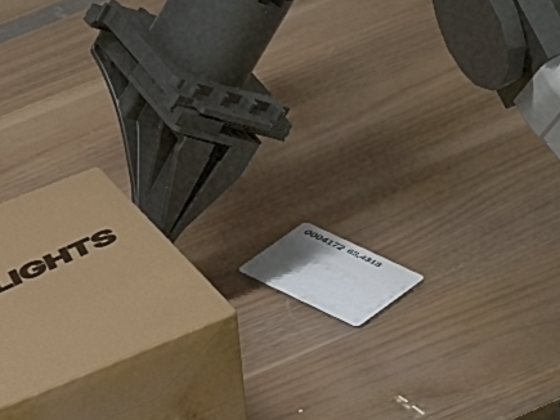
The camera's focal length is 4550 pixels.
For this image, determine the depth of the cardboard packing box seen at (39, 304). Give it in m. around 2.26 m
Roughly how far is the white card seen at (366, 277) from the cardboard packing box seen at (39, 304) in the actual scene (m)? around 0.22 m
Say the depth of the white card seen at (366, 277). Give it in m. around 2.40 m
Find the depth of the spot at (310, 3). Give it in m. around 2.63 m
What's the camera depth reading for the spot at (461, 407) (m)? around 2.31 m
